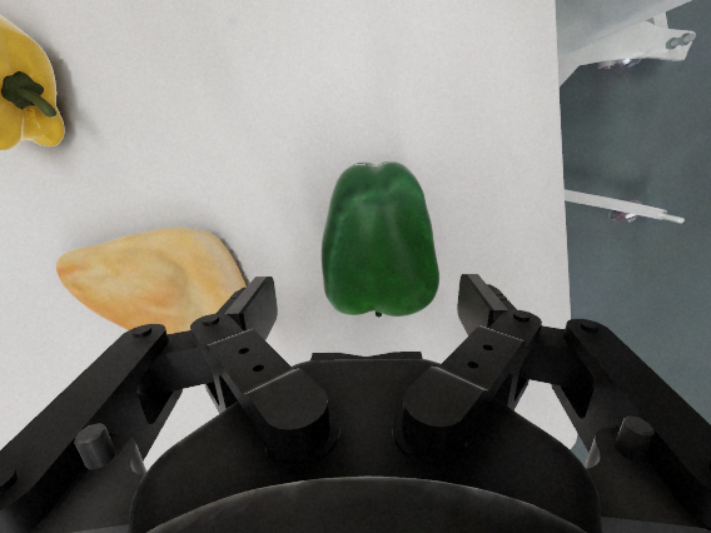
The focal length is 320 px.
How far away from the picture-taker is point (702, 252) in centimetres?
104.9

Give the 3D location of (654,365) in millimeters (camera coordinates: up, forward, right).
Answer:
(-401, 1220, 1199)

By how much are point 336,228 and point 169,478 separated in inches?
5.36

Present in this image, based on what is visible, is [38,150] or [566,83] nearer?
[38,150]

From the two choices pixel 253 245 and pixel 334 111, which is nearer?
pixel 334 111

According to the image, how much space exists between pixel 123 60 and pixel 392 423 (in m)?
0.255

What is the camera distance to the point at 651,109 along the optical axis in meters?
0.905

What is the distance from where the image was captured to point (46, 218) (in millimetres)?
242

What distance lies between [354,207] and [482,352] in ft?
0.372

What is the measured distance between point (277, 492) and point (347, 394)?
4.7 cm

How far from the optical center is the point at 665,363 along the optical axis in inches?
47.82

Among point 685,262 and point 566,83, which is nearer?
point 566,83

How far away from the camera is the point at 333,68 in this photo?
0.202 metres

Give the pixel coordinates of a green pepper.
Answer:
[369, 203]

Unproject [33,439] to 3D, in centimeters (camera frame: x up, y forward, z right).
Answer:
(-3.4, 6.6, -6.3)

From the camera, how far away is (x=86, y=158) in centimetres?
22.6

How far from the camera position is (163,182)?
23.0 centimetres

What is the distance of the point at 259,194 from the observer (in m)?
0.231
